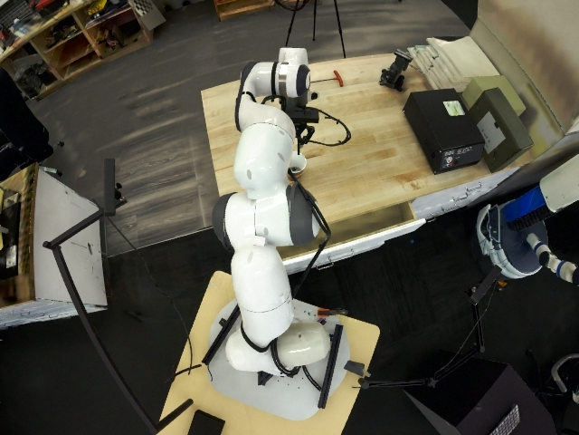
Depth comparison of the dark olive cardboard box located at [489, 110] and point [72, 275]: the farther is point [72, 275].
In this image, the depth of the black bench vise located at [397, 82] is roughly one hundred twenty-six centimetres.
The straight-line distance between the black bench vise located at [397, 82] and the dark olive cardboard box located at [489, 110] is forty-seven centimetres.
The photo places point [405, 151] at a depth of one hundred seventeen centimetres.
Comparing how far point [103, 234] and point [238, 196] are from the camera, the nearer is point [238, 196].
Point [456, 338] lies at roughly one hundred seventy-one centimetres from the camera.
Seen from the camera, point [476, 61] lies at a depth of one hundred twenty centimetres.
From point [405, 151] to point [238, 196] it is ninety centimetres.
